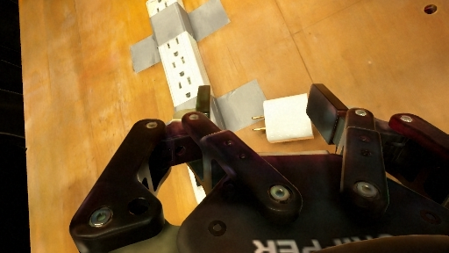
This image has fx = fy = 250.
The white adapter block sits 24 cm from the camera.
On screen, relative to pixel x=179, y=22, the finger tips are lower.
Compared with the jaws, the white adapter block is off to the right.
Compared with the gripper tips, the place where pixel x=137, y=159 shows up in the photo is lower.
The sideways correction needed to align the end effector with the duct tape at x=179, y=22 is 7 cm left.
